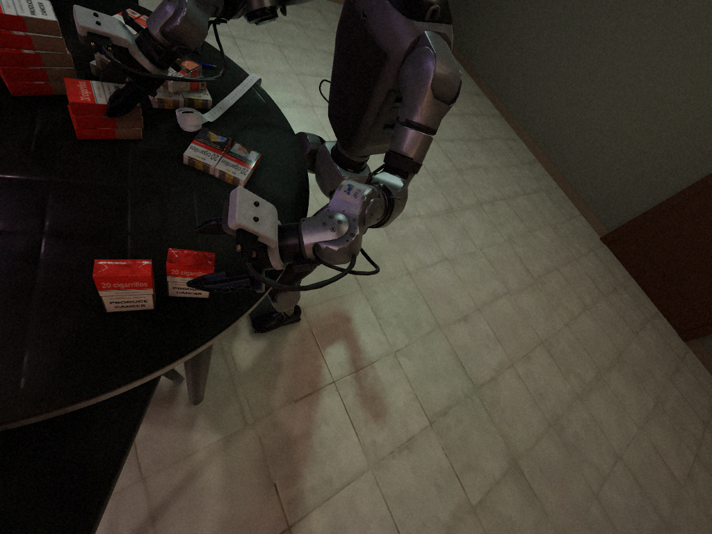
Operator: Using depth, how far is the cigarillo pack at <99, 94> from pixel <439, 414>?
Robot: 1.470 meters.
Operator: Between the flat cigarette pack at <203, 153> and pixel <125, 124>, what's the distance?
Robot: 0.123 meters.
Operator: Is the cigarillo pack at <99, 94> less than 1 meter out from the lens? (yes/no)
Robot: Yes.
Operator: Identify the one closer to the camera: pixel <135, 290> or the flat cigarette pack at <203, 153>.
Robot: Pixel <135, 290>.
Operator: is pixel <125, 124> closer than 0.31 meters to the camera
(yes/no)
Robot: No.
Operator: Tell me which of pixel <160, 468> and pixel <473, 480> is more distant from the lens.
Robot: Pixel <473, 480>.
Operator: Which object lies further away from the lens, pixel <253, 136> or pixel <329, 512>?
Robot: Pixel <329, 512>.
Operator: So how far away from us is pixel <439, 414> in this picture?
Robot: 1.387 meters.
